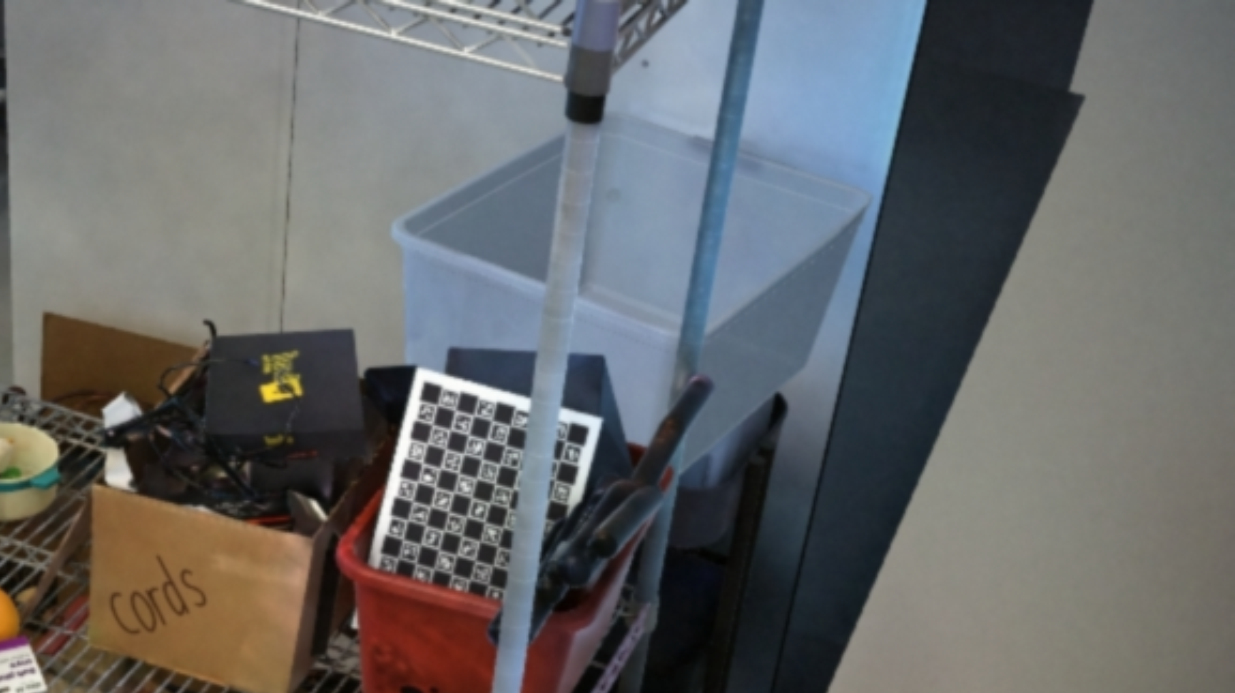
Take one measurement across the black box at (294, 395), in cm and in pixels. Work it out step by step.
Physical size ~ 15.7 cm
Opposite edges: (205, 400), (359, 392)
Size in pixels = sqrt((359 - 205)**2 + (400 - 392)**2) = 154 px
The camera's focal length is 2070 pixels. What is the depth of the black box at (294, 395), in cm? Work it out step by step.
Depth = focal length * physical size / size in pixels = 2070 * 15.7 / 154 = 211.0 cm
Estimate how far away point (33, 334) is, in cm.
335.5
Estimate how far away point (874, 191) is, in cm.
266.7
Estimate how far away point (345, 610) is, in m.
2.273
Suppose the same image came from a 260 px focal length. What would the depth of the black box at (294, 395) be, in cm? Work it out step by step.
Depth = focal length * physical size / size in pixels = 260 * 15.7 / 154 = 26.5 cm
